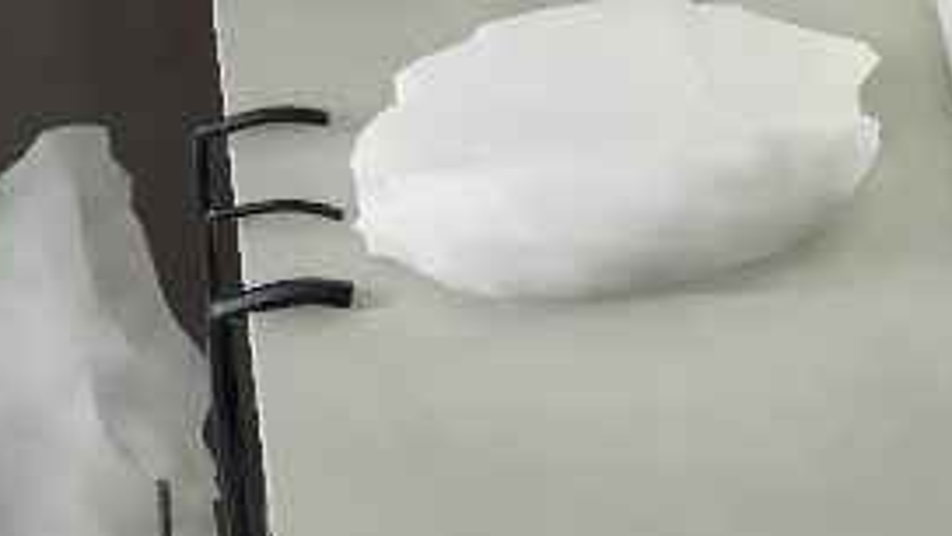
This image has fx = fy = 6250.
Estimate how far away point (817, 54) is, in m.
1.796
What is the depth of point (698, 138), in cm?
174.0
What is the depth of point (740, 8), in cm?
180.6
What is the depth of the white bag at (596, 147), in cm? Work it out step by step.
Physical size ≈ 14.9 cm
Endpoints: (354, 172), (878, 119)
Apparent size = √((878 - 354)² + (172 - 119)²) = 527 px
Depth = focal length × physical size / apparent size = 6250 × 14.9 / 527 = 176.7 cm
